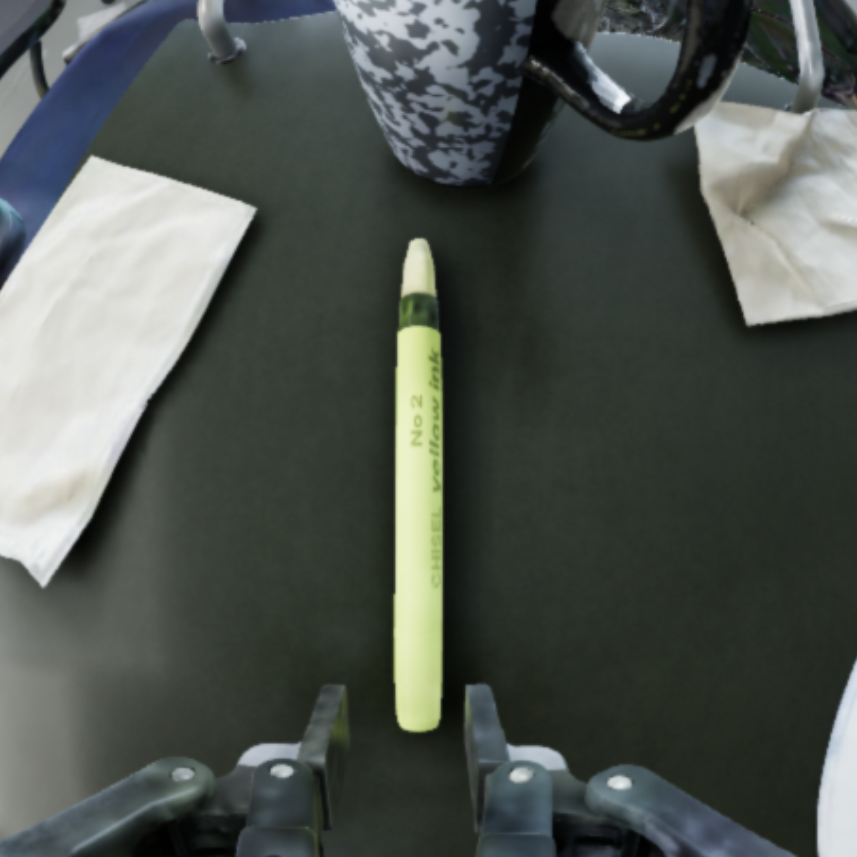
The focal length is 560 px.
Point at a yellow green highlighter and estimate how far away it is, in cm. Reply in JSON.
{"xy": [417, 507], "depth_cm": 15.9}
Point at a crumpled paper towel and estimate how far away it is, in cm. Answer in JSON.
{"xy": [848, 229], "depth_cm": 18.7}
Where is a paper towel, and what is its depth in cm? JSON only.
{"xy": [38, 347], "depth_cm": 18.9}
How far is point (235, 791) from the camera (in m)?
0.088
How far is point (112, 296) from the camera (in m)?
0.194
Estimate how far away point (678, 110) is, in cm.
9.4
